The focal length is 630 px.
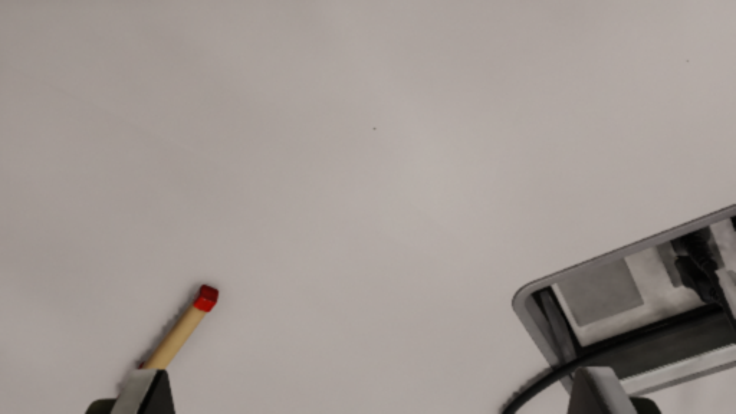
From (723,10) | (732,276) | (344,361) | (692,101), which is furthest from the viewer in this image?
(344,361)

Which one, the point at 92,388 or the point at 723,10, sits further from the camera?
the point at 92,388

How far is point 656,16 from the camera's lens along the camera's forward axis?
0.865 ft

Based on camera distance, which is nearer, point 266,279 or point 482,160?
point 482,160

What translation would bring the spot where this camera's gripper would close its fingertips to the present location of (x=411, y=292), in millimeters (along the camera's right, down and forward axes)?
(25, 16, 227)

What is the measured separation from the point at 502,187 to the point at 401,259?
7.1cm

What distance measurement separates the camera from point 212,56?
0.268 metres

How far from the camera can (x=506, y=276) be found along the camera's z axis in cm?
36.6

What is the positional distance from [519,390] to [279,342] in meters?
0.176

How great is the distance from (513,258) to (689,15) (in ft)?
0.501

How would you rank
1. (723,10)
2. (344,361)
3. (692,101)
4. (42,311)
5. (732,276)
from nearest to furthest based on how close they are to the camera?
(723,10) < (692,101) < (732,276) < (42,311) < (344,361)

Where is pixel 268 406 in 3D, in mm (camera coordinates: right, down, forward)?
(-71, 142, 446)

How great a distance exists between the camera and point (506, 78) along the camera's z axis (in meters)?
0.280

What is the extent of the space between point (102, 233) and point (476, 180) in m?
0.198

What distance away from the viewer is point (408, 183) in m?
0.318

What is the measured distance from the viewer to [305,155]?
304mm

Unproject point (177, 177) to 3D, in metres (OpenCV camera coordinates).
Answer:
(-0.094, -0.015, 0.310)

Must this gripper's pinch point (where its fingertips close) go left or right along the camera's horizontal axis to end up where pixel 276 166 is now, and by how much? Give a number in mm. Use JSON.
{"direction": "left", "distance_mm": 46}

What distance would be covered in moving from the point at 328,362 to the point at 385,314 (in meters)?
0.061

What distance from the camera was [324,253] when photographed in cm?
34.8

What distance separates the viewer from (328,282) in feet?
1.193

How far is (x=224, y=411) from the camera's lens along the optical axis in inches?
17.65

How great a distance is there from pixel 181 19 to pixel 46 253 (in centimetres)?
16.5

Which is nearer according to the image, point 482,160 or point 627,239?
point 482,160

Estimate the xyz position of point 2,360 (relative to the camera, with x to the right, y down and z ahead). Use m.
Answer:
(-0.234, 0.098, 0.400)

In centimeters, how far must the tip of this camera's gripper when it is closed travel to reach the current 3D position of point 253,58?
16.7

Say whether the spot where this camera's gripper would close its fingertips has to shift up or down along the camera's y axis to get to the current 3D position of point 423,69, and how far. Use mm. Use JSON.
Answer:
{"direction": "up", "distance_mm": 95}
